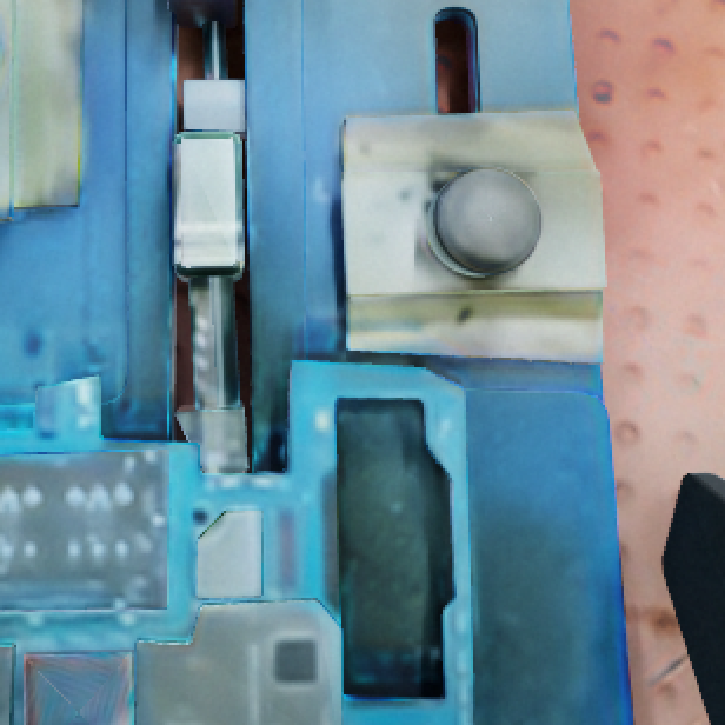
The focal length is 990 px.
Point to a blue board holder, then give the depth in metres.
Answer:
(69, 497), 0.106 metres

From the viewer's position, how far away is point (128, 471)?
107 millimetres

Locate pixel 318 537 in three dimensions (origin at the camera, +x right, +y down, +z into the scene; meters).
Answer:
(-0.005, 0.018, 0.110)

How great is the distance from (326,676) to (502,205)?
5.2cm

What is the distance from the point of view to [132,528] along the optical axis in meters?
0.107

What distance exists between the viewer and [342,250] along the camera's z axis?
0.384 feet

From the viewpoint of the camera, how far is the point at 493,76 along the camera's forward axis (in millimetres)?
119

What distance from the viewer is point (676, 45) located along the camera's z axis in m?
0.131

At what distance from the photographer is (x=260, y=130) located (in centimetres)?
11.4

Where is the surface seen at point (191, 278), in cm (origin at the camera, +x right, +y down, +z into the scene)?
(-1.9, -1.0, 11.0)

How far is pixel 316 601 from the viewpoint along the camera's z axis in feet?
0.360

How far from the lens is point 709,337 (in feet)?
0.434
